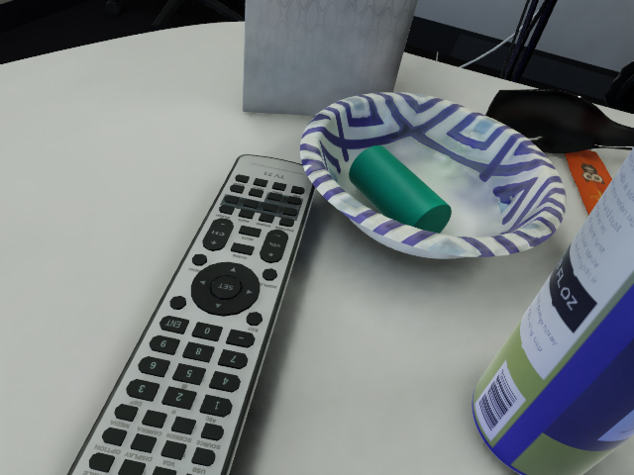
how about the green cylinder at (416, 197), is it farther than 45 cm from the camera
(Y/N)
N.
If I'm looking through this camera, how far away is the remote control at (255, 218) (centimeters)? Tell me briefly.
About 24.7 cm from the camera.
please estimate depth for the spot at pixel (98, 104)
(Unit: centimeters) Tell me briefly.
34.3 cm from the camera.
Can you tell how far the spot at pixel (360, 282) is from the camera (centimeters)? Answer in a sentence.
That's 25.3 cm.
Range to the spot at pixel (116, 178) (centimeters)? Answer in a sentence.
The spot at pixel (116, 178) sits about 28.9 cm away.
Find which of the spot at pixel (481, 289) and the spot at pixel (45, 458) lies farther from the camera. Answer in a sentence.
The spot at pixel (481, 289) is the farther one.
